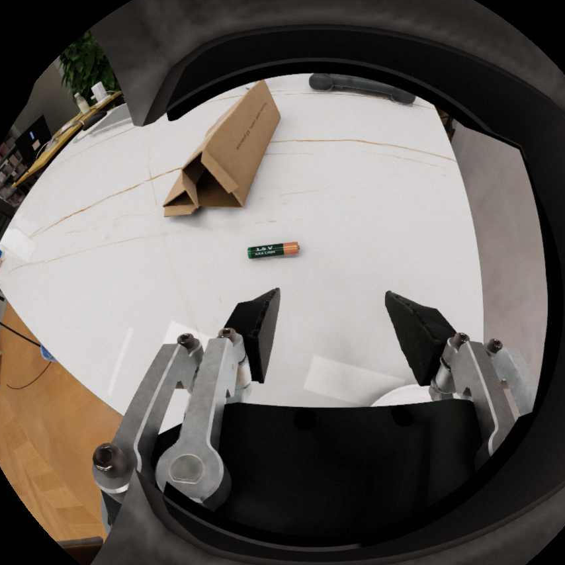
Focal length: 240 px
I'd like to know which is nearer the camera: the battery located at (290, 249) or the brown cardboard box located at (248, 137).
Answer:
the battery
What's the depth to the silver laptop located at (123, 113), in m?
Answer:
0.49 metres
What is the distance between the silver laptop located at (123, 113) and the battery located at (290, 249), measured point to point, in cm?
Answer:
76 centimetres
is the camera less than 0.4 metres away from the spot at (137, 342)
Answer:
yep
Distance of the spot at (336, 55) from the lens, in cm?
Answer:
1 centimetre
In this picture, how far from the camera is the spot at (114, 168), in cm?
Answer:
34 centimetres
